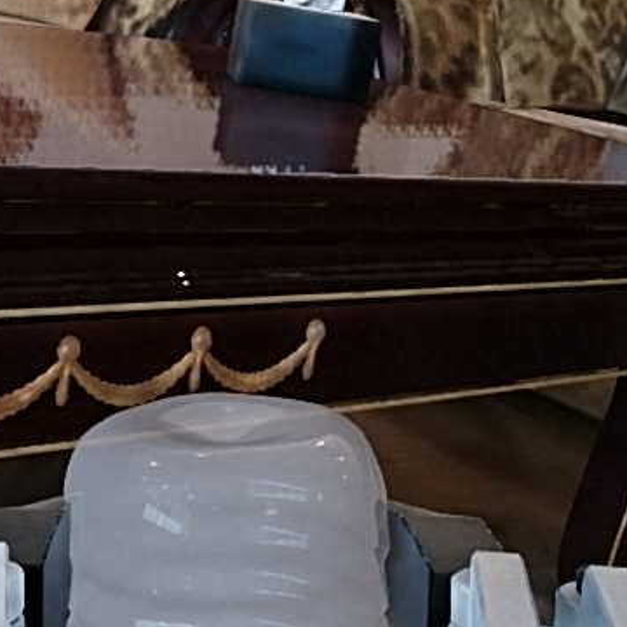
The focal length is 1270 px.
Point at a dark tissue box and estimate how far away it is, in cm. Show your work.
Position in the image: (335, 40)
Endpoints: (231, 38), (374, 62)
Size in the image = sqrt((374 - 231)**2 + (62 - 38)**2) = 145 px
Real size ~ 16.7 cm
Depth = focal length * real size / size in the image = 1270 * 16.7 / 145 = 146.3 cm
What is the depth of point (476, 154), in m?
1.13
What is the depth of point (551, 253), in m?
1.14
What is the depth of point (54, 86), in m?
1.10
